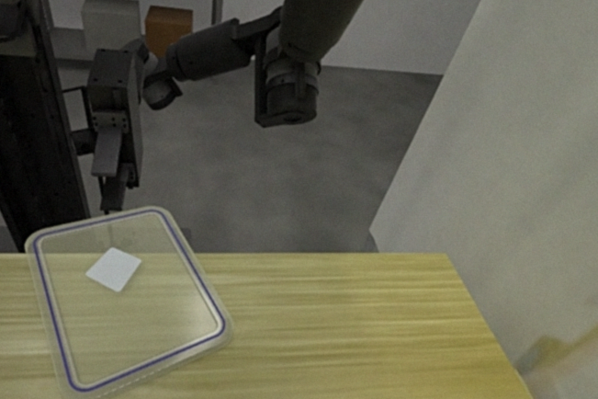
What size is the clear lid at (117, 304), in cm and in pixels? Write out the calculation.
True span: about 14.9 cm
Endpoints: (43, 323), (211, 282)
Span in the image = sqrt((211 - 43)^2 + (323 - 282)^2) = 173 px
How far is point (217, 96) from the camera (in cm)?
225.0
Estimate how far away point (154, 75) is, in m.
0.623
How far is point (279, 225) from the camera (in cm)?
154.7
